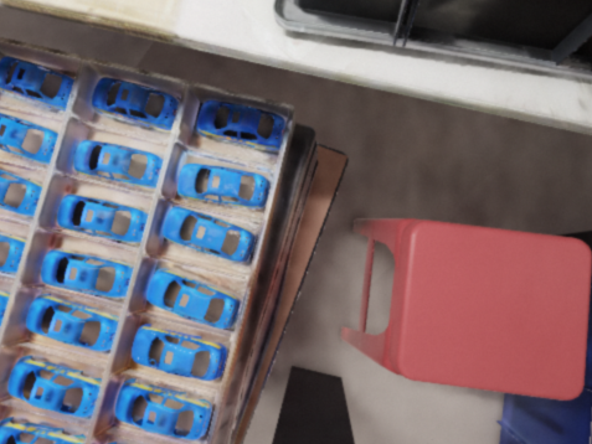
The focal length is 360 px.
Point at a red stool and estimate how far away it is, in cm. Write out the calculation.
Location: (534, 333)
Edges: (458, 386), (478, 225)
Apparent span = sqrt((478 - 458)^2 + (386 - 225)^2) = 162 px
Actual span ≈ 24.2 cm
Distance from the camera = focal length * actual span / apparent span = 360 * 24.2 / 162 = 53.8 cm
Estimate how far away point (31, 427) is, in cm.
48.7
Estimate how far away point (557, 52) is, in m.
0.276
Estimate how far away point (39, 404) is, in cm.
46.4
